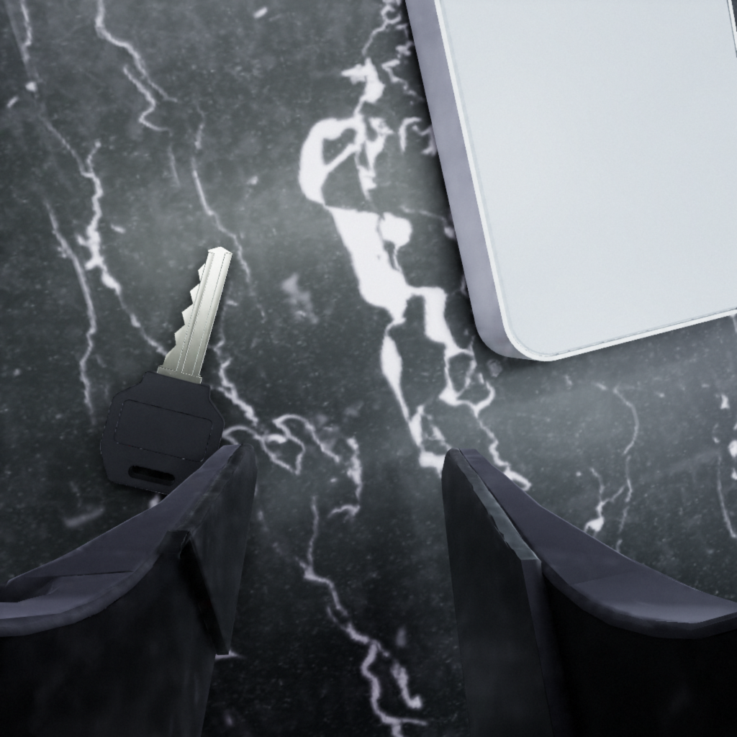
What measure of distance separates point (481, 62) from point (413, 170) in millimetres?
31

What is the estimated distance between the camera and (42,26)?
160mm

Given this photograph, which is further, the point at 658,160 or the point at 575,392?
the point at 575,392

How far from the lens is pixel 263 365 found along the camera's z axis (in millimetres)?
173

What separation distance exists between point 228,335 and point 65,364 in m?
0.04

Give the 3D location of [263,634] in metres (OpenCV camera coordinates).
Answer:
(-0.026, 0.067, 0.177)

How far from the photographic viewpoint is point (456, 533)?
134 millimetres

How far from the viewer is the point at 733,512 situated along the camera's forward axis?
7.76 inches

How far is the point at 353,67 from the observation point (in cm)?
17.2

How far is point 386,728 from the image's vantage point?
184mm

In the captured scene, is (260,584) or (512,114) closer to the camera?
(512,114)

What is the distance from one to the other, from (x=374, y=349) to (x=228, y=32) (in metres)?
0.08

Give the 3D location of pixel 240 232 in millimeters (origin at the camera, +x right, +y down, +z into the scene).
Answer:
(-31, -33, 170)

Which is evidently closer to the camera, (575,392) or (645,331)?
(645,331)

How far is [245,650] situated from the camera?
0.580 feet

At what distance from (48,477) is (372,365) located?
82mm

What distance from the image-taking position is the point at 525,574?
0.09 metres
